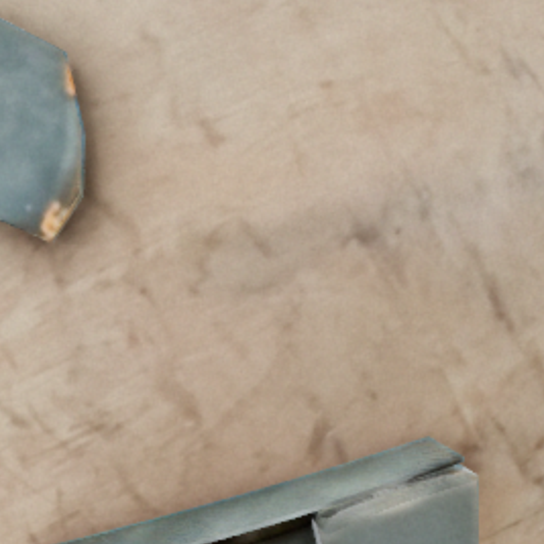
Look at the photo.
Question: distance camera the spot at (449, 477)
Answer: roughly 23.5 centimeters

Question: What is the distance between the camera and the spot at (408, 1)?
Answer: roughly 26.5 centimeters

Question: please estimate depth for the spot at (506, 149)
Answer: roughly 27.8 centimeters

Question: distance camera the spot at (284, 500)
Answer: roughly 23.4 centimeters

